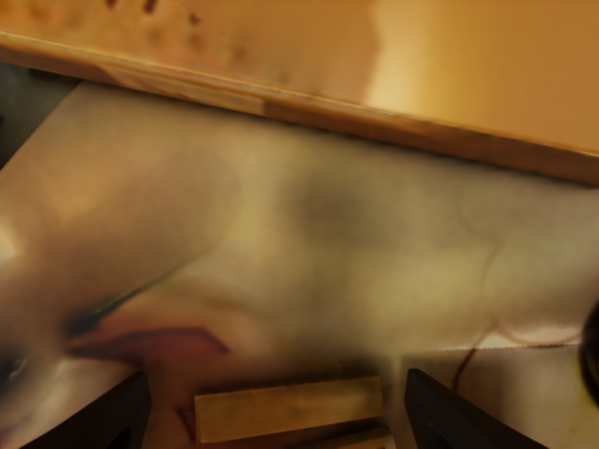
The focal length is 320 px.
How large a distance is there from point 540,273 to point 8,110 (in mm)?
193

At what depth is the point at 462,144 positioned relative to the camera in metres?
0.092

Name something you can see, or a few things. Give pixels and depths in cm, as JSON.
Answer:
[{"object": "small wooden strip", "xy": [288, 403], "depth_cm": 11.0}]

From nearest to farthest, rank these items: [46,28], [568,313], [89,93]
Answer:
1. [46,28]
2. [89,93]
3. [568,313]

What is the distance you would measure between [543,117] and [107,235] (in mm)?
123

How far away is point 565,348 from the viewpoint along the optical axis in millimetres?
119

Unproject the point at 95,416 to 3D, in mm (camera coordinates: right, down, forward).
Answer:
(-47, 44, 70)

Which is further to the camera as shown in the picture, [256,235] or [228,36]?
[256,235]

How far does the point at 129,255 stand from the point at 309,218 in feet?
0.202

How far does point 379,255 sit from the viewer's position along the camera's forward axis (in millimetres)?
110

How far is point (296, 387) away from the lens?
11.0cm

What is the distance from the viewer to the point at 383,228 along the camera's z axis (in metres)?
0.110

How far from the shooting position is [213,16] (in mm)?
70

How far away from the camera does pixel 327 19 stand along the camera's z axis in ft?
0.237

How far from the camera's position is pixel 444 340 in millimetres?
115

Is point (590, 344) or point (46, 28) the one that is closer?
point (46, 28)

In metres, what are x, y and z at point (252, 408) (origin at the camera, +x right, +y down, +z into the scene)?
(-0.016, 0.063, 0.109)

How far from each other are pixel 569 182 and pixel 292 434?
124mm
